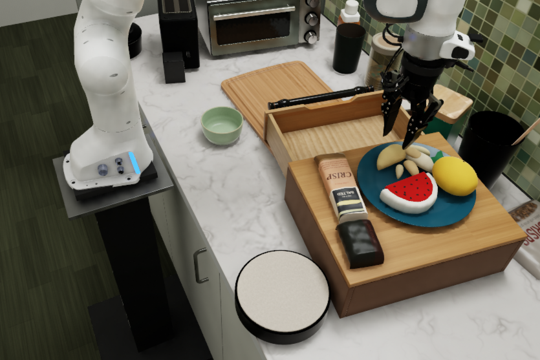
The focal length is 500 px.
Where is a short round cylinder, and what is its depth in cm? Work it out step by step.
Location: (279, 295)
Endpoints: (234, 297), (331, 297)
Apparent size = 331 − 234 = 97 px
Physical size ≈ 19.0 cm
Distance from the camera = focal length × physical size / apparent size = 500 × 19.0 / 97 = 97.9 cm
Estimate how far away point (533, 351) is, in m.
0.979
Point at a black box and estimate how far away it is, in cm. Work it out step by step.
Location: (173, 72)
Endpoints: (172, 51), (175, 83)
Apparent size = √((175 − 172)² + (83 − 51)²) = 32 px
Physical size ≈ 9.5 cm
Distance from the camera = focal length × physical size / apparent size = 500 × 9.5 / 32 = 148.4 cm
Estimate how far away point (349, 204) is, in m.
1.014
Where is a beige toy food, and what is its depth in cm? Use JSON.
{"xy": [387, 158], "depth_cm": 111.2}
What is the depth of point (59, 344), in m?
1.881
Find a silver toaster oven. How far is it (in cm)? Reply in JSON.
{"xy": [271, 9], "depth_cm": 158.0}
